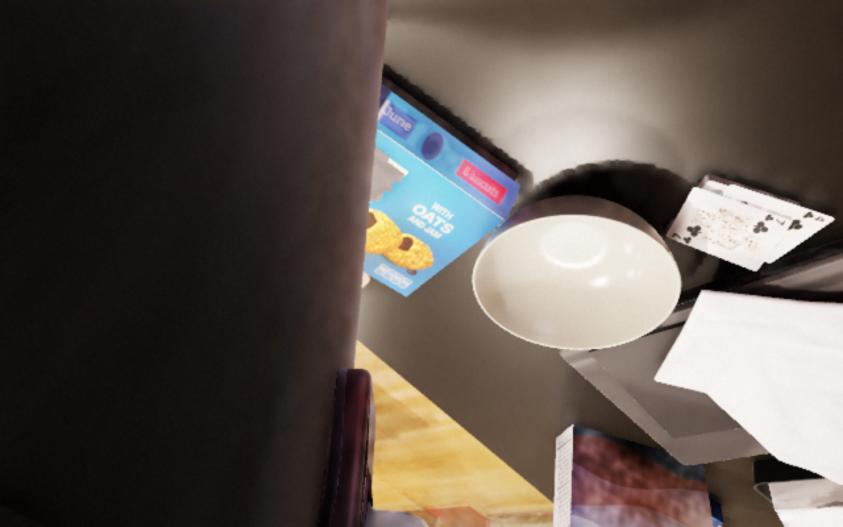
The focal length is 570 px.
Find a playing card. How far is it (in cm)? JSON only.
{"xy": [731, 225], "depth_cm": 45.4}
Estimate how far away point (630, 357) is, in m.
0.574
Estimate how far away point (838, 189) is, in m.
0.427
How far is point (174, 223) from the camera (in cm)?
6.9
